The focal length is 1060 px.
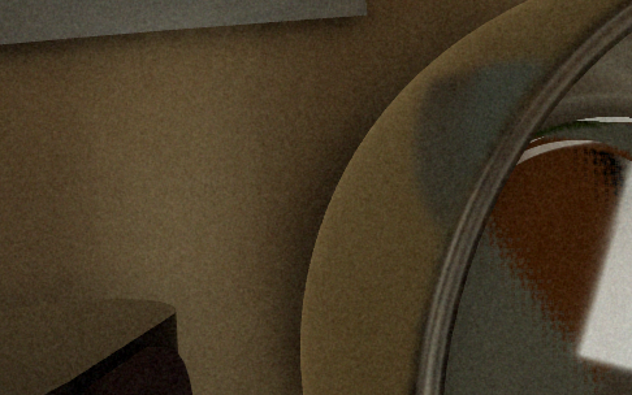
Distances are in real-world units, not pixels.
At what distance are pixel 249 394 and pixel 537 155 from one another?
61mm

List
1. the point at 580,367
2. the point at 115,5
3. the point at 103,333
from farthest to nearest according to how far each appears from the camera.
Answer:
the point at 580,367, the point at 115,5, the point at 103,333

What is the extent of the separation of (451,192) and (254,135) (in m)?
0.061

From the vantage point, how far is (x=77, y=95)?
0.158 metres

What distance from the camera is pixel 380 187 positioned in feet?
0.422

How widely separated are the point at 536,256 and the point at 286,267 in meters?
0.041

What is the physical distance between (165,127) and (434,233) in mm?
63

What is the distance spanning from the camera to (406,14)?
0.176 meters

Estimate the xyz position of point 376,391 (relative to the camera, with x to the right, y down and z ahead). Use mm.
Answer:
(7, 22, 117)

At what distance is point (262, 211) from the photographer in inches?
6.67

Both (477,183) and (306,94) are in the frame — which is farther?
(306,94)

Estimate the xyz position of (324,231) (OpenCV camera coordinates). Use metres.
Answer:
(0.001, 0.005, 0.145)

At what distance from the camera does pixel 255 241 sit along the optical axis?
17.0 cm

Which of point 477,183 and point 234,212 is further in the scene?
point 234,212

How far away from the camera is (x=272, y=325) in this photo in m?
0.172

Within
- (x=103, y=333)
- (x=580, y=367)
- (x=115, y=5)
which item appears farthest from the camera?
(x=580, y=367)

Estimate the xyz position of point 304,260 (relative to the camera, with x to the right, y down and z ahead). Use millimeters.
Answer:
(-2, 10, 173)

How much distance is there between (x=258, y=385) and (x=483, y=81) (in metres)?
0.072

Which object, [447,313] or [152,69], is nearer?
[447,313]

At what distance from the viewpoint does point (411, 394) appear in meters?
0.110

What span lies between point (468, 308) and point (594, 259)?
2.5 cm

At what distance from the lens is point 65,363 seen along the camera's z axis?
0.094 metres

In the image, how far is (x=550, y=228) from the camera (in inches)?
6.80
